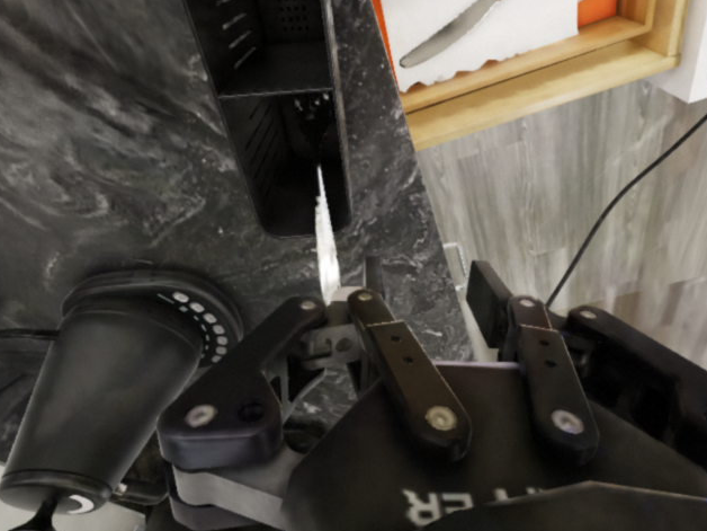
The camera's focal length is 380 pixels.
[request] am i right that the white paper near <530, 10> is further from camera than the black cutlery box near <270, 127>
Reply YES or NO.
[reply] YES
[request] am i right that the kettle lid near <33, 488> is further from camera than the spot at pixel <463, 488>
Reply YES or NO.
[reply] YES
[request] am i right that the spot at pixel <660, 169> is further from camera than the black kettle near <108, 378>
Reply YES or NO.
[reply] YES
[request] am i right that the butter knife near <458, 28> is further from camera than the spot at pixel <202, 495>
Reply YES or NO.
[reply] YES
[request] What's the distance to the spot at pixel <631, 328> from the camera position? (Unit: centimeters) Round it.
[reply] 11 centimeters
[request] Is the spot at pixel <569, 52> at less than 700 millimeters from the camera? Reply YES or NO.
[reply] YES
